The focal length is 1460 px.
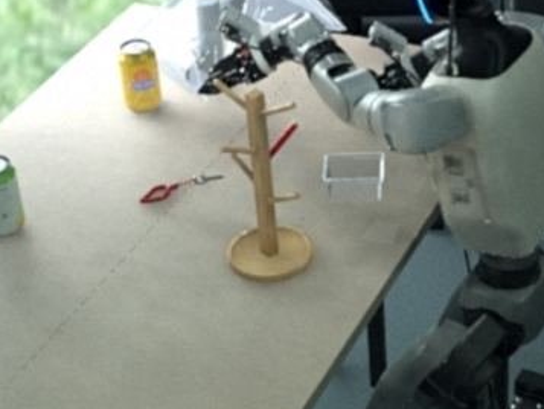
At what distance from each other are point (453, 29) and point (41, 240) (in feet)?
2.367

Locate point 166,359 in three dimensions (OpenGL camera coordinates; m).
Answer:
(-0.140, -0.206, -1.946)

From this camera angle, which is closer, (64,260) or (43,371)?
(43,371)

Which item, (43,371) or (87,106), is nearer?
(43,371)

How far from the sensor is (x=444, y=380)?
2.083 metres

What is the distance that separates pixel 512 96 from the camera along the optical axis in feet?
6.282

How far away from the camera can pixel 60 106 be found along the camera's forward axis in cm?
253.7

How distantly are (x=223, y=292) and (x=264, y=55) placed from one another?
0.374 m

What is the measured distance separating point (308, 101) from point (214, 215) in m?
0.360

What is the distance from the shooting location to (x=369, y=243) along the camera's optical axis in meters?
2.128

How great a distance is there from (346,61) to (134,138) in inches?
19.37

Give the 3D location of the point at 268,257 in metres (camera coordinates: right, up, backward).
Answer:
(-0.004, -0.076, -2.101)

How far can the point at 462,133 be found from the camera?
1.895m

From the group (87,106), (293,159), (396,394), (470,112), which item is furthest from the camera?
(87,106)

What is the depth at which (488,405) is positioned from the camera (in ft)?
8.244

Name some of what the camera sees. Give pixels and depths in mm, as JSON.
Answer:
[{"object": "yellow drink can", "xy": [137, 95], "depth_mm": 2466}, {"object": "translucent plastic box", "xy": [340, 171], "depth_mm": 2261}, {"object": "wooden tree stand", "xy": [279, 260], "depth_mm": 2096}]

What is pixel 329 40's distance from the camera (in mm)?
2106

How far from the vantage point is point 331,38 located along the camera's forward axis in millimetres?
2111
